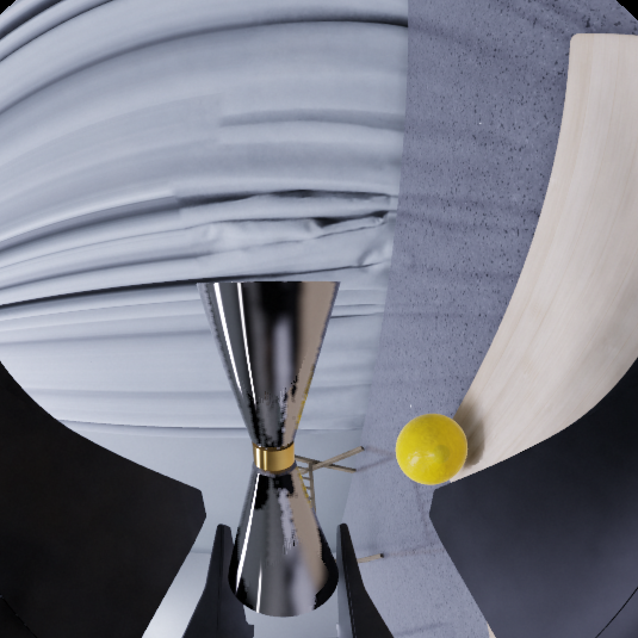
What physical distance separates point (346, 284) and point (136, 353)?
47.9 cm

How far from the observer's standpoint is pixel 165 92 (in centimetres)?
33.9

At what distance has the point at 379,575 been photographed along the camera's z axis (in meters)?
0.570

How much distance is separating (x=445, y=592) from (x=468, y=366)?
0.975ft

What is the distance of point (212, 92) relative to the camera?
1.161 ft

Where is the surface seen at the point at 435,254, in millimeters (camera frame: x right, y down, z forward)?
(140, -79, 353)

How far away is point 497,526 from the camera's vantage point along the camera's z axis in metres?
0.048

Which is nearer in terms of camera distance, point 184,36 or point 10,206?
point 184,36

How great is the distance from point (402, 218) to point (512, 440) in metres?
0.366

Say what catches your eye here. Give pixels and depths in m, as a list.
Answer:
- yellow lemon (440,456): 0.211 m
- wooden rack (323,464): 0.818 m
- silver metal jigger (276,544): 0.079 m

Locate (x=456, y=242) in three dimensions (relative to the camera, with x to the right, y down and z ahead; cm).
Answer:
(14.4, -8.2, 30.1)

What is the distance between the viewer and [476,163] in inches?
9.52

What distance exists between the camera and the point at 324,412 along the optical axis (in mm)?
773

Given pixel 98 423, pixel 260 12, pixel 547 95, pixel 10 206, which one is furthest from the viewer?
pixel 98 423

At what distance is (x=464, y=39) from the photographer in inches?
7.84

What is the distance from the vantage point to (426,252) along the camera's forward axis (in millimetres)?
381

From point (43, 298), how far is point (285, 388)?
0.783 m

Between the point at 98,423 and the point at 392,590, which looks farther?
the point at 98,423
